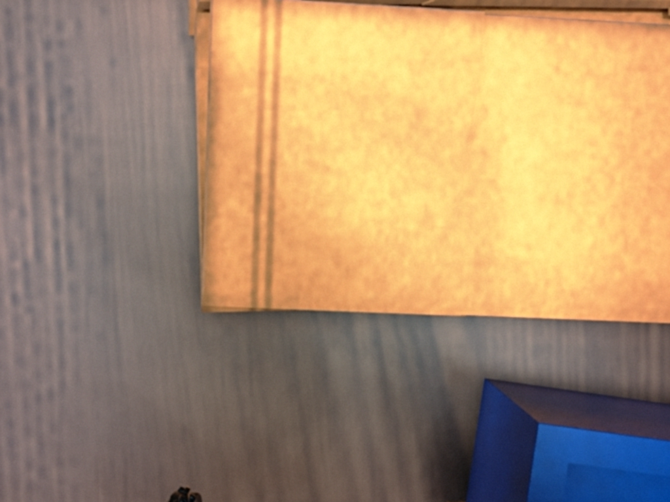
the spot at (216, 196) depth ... 0.142 m
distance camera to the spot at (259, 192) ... 0.142 m
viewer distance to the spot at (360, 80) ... 0.141 m
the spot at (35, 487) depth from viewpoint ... 0.152 m
